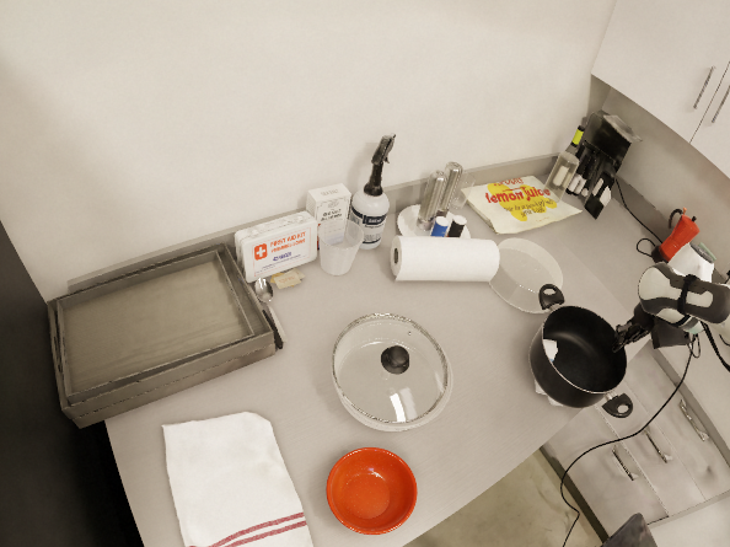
1. Measure the width of the paper towel roll at [449, 252] from the image. (Unit: cm) No need to be exact. Answer in a sentence.
I'd estimate 11 cm.
